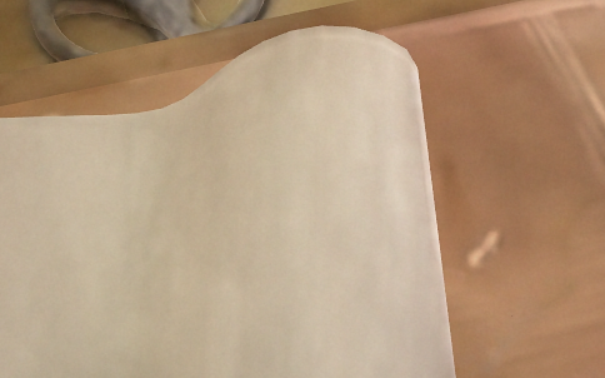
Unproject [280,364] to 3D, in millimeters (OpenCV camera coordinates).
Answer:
(-5, 41, 184)

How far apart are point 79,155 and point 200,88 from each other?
4.6 cm

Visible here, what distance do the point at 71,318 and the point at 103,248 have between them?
24mm

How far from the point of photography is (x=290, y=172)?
21.5cm

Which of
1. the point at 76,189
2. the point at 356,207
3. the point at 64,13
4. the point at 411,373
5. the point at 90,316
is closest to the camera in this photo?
the point at 411,373

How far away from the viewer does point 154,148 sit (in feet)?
0.872

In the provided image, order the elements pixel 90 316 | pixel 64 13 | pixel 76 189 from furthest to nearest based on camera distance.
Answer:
pixel 64 13
pixel 76 189
pixel 90 316

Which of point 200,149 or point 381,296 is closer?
point 381,296

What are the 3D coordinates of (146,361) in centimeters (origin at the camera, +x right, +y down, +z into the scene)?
(-4.3, 4.7, 21.9)

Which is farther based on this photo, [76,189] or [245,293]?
[76,189]

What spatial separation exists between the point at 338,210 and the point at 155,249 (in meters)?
0.065

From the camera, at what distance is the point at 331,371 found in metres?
0.180

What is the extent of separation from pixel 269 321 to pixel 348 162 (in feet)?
0.161

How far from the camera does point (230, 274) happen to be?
20.8 centimetres

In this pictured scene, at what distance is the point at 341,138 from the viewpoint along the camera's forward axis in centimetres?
21.9

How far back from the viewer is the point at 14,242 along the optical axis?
9.83 inches

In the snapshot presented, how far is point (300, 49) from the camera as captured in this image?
0.240 m

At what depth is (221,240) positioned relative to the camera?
0.218 m

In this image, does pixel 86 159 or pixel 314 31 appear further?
pixel 86 159

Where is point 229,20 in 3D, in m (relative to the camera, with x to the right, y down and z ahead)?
(-0.116, -0.266, 1.285)

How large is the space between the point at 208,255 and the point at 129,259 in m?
0.035

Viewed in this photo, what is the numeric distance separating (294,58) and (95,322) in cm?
9.7

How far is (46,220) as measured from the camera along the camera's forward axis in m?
0.254
